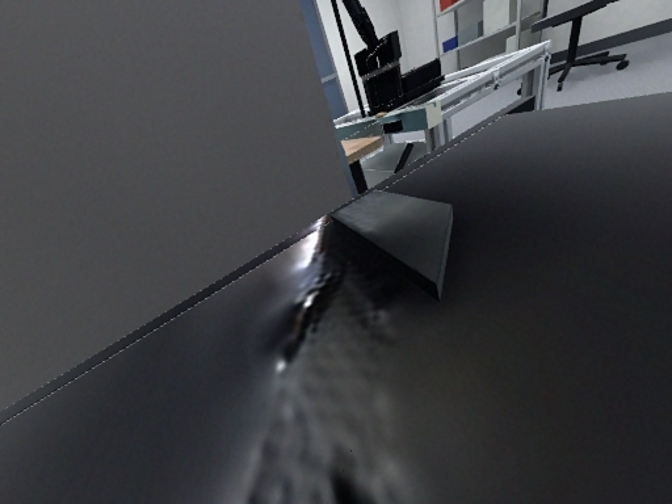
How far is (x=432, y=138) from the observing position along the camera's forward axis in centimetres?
48.1

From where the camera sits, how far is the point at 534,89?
562 millimetres

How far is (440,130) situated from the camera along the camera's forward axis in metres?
0.450

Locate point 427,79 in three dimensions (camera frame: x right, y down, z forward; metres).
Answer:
(0.227, -0.430, 0.562)

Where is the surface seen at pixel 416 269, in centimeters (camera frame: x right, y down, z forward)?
(2.3, 0.5, 6.6)

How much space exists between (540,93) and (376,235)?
0.790m

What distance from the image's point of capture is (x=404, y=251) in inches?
2.91

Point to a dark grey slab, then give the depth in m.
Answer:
[374, 223], 0.095 m

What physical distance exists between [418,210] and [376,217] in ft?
0.058

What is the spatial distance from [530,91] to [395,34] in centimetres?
38.7

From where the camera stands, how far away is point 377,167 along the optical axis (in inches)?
31.78

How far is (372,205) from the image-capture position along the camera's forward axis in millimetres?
110

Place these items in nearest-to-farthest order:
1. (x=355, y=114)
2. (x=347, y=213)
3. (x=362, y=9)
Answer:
1. (x=347, y=213)
2. (x=362, y=9)
3. (x=355, y=114)

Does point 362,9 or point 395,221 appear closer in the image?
point 395,221

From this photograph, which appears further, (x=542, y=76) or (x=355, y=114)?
(x=355, y=114)

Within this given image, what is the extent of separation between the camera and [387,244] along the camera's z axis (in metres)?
0.080

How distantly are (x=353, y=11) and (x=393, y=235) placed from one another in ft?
2.026

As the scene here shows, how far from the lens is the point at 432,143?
48.7 cm
